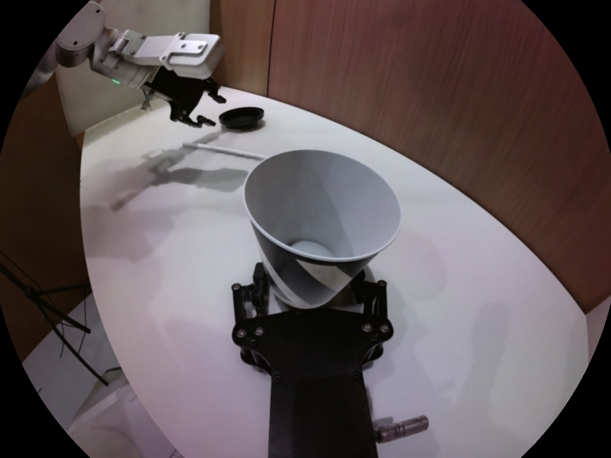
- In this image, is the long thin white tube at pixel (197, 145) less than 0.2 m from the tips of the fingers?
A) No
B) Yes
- A
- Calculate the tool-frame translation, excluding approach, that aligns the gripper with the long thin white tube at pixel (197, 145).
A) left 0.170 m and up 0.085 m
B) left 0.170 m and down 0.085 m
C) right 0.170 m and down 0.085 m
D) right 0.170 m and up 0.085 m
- A
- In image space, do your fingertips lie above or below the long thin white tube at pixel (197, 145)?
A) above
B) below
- B
